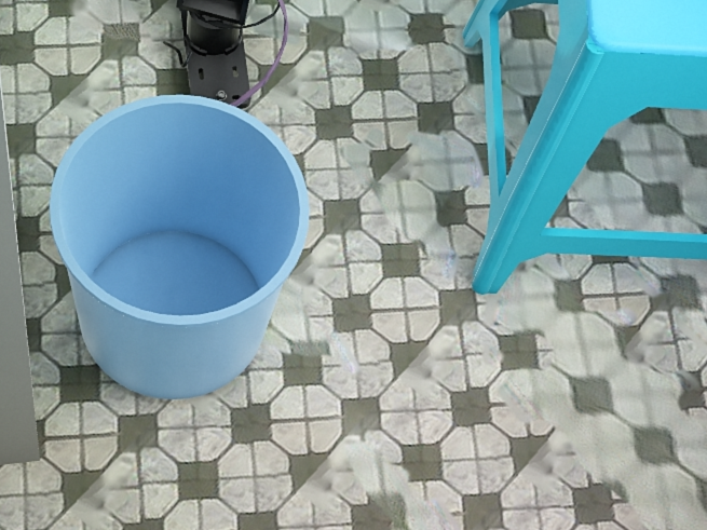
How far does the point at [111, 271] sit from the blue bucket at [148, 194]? about 11 cm
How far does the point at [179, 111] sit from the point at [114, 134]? about 7 cm
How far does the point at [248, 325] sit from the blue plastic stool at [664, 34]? about 52 cm
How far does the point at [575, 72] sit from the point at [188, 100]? about 41 cm
